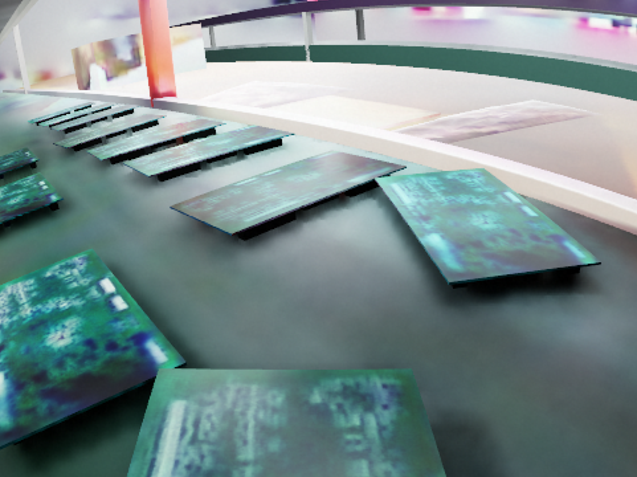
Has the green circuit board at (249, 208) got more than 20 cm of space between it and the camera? Yes.
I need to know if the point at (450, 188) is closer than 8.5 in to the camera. No.
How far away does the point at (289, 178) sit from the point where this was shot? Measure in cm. 46.7
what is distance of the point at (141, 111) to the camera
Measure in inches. 42.6
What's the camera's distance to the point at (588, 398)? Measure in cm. 20.5
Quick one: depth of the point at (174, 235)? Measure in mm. 412
